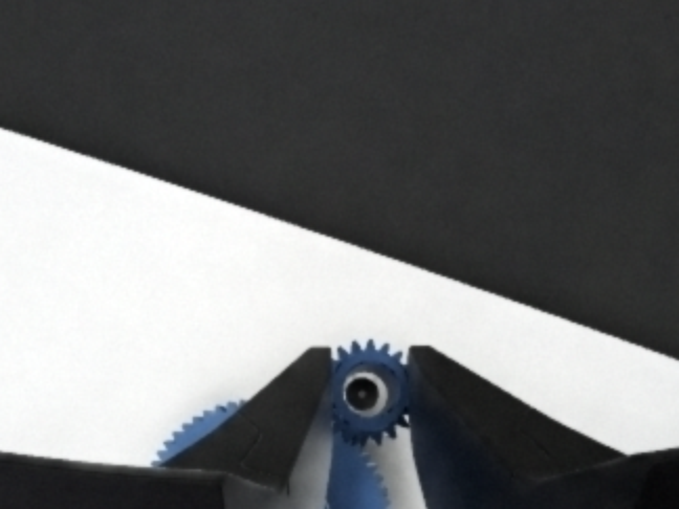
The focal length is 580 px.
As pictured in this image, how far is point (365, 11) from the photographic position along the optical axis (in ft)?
0.622

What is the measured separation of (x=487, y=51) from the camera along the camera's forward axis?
0.185 m

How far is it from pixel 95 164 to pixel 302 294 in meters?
0.076

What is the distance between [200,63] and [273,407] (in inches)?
5.54

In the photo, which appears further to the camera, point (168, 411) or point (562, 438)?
point (168, 411)

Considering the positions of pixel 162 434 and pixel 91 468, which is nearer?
pixel 91 468

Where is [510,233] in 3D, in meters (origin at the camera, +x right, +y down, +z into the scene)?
(0.051, -0.006, 0.166)

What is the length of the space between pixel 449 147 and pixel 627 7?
4.15 inches

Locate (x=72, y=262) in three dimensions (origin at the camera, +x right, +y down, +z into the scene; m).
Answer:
(-0.077, 0.002, 0.155)

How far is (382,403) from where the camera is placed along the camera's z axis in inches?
5.71

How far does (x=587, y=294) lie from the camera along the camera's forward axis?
161mm

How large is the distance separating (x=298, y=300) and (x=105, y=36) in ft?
0.398

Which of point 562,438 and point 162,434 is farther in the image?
point 162,434

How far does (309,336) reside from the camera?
0.150 meters

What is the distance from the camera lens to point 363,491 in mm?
130

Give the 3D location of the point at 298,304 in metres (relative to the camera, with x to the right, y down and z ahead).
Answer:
(-0.011, 0.013, 0.152)

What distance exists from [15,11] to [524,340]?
219mm

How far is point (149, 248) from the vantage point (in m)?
0.156

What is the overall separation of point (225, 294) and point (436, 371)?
7.8cm

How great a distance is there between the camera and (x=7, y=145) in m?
0.166

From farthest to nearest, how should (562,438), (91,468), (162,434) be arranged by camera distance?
(162,434)
(562,438)
(91,468)

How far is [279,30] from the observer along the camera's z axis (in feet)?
0.612

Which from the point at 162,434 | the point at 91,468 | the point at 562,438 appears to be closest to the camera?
the point at 91,468
